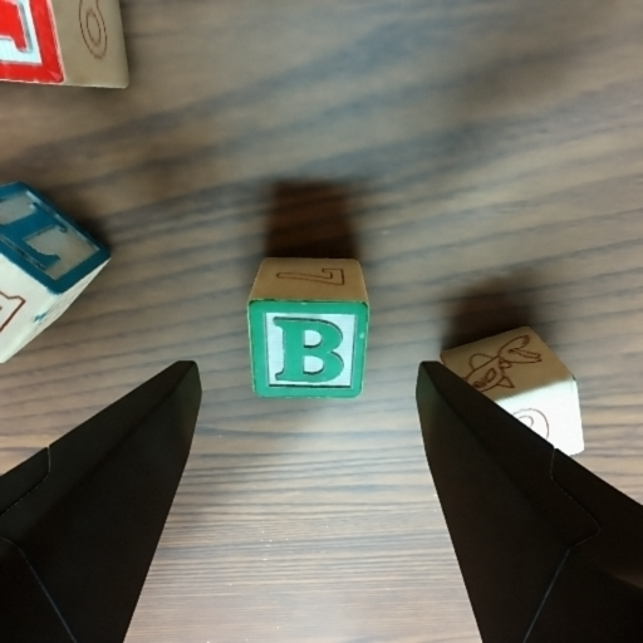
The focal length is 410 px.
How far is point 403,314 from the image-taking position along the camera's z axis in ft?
0.441

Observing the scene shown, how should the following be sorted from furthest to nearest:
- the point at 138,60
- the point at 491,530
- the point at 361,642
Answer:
the point at 361,642 > the point at 138,60 > the point at 491,530

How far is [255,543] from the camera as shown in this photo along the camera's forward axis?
192 mm

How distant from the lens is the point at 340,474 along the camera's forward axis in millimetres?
170

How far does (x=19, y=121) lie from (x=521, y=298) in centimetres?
15.2

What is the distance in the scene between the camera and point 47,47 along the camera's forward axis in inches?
2.91

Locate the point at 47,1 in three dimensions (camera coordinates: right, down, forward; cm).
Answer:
(-4.7, -5.5, 7.1)

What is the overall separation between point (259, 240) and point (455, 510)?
0.285 ft

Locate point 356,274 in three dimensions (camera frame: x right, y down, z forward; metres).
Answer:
(0.010, -0.013, 0.113)

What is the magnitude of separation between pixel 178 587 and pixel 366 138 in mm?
226

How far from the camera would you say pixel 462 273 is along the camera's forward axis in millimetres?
127

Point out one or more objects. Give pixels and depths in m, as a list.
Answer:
- block [298, 338]: 0.103 m

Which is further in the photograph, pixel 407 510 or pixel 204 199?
pixel 407 510

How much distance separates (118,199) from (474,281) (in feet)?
0.356

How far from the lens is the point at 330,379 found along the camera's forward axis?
110mm

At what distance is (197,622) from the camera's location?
225mm

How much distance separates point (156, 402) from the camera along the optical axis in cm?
7.4

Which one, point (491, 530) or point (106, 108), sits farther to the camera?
point (106, 108)
